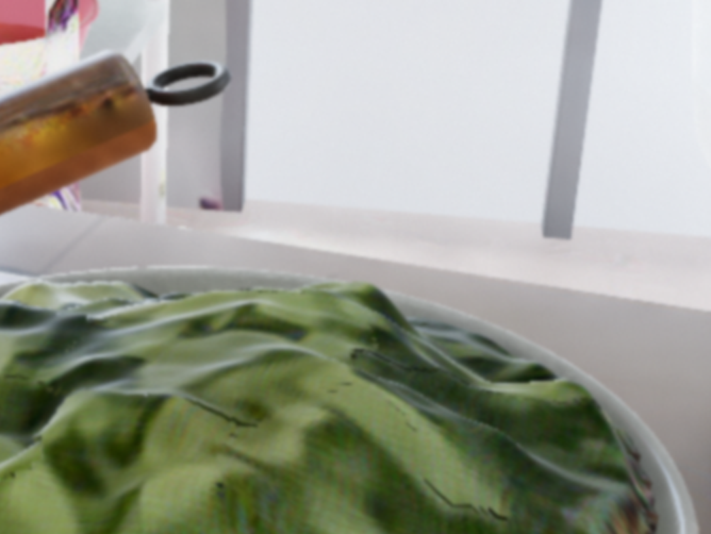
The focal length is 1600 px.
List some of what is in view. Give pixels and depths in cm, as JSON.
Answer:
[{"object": "chopped greens", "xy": [280, 344], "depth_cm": 25.0}]

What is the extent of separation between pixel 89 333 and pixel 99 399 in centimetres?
3.7

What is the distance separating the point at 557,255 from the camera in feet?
7.416

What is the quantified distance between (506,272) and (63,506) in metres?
1.993

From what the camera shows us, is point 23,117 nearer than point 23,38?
Yes

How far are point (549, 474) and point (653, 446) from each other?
0.035 meters

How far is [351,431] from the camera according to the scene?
0.229 m

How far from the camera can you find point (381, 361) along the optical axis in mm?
255

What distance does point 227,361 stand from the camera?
24.4 centimetres

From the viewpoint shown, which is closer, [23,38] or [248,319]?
[248,319]

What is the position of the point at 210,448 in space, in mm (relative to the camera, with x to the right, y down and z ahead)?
(-20, 25, 221)

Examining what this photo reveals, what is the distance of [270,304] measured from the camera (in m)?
0.263

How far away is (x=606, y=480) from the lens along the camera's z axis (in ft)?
0.835

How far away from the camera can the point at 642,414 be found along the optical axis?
440 millimetres

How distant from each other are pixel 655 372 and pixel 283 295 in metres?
0.218

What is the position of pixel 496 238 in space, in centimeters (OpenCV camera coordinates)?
(20.1, -4.0, 230.2)

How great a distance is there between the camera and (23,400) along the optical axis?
0.248 m

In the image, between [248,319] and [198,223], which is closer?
[248,319]
